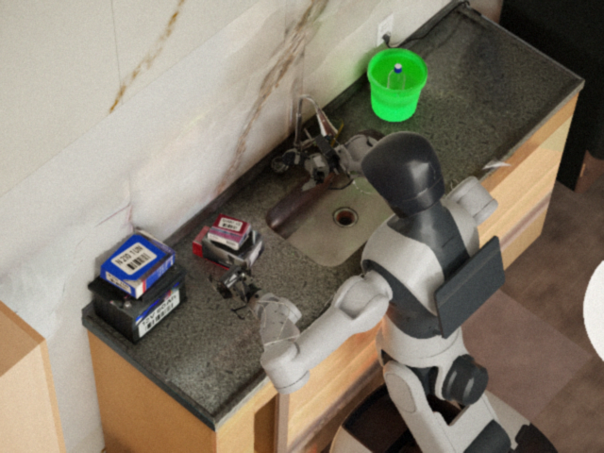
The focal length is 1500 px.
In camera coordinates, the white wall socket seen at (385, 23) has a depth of 4.8m.
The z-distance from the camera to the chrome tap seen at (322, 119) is 4.5m.
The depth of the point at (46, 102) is 3.6m.
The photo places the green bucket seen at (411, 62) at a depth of 4.9m.
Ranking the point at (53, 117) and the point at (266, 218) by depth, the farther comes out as the point at (266, 218).
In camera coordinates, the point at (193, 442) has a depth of 4.4m.
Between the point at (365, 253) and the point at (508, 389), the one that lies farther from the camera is the point at (508, 389).
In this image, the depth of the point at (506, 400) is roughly 5.3m.
